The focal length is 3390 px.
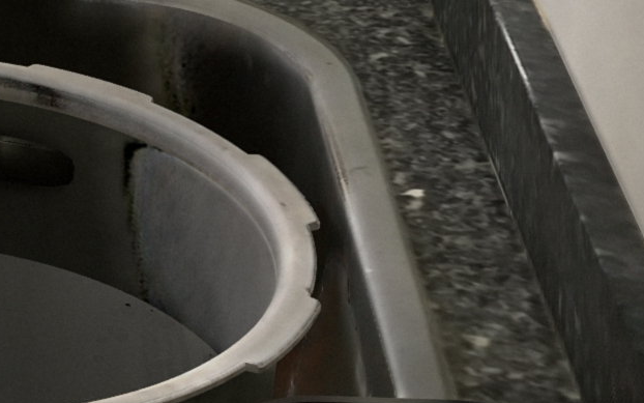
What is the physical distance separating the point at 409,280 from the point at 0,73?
0.227 meters

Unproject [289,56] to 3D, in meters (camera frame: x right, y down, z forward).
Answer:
(-0.014, -0.063, 1.484)

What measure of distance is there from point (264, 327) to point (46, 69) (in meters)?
0.229

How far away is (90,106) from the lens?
55.73 inches

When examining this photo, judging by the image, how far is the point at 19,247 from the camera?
4.772 feet

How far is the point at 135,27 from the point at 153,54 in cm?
1.5

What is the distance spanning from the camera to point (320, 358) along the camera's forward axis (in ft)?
4.512

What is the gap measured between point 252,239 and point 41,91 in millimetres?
126

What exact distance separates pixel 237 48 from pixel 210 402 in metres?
0.309

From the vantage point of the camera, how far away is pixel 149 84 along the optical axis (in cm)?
153.4

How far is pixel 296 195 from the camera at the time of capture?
135.2 centimetres

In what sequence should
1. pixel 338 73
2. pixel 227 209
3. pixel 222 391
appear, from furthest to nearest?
pixel 338 73
pixel 227 209
pixel 222 391

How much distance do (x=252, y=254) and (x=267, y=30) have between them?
17.0 centimetres

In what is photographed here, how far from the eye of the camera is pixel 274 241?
1325 millimetres

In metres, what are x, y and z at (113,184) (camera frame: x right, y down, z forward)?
(-0.088, -0.007, 1.423)

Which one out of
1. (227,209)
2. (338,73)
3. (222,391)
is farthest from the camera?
(338,73)

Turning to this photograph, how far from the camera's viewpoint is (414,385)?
4.021ft

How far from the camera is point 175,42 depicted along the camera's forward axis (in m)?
1.524

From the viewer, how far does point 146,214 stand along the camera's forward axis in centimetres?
141.8

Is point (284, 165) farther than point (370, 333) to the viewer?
Yes

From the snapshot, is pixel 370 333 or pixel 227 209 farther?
pixel 227 209

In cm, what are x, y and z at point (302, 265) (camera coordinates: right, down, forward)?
(-0.7, 2.5, 129.8)
